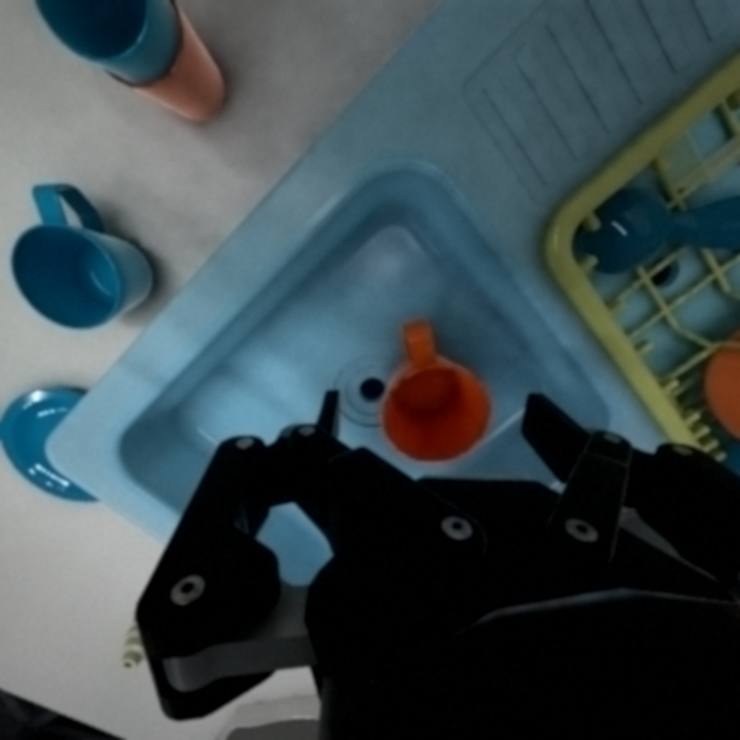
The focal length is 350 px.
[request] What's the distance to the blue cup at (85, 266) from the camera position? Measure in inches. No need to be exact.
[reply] 9 in.
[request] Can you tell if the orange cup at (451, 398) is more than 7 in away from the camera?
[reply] Yes.
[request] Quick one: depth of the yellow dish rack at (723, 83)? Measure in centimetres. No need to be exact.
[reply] 12 cm.
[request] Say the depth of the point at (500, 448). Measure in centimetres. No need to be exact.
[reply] 22 cm.
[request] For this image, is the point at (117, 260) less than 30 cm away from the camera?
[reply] Yes.
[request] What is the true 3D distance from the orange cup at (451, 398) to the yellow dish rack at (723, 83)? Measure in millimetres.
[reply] 166 mm.
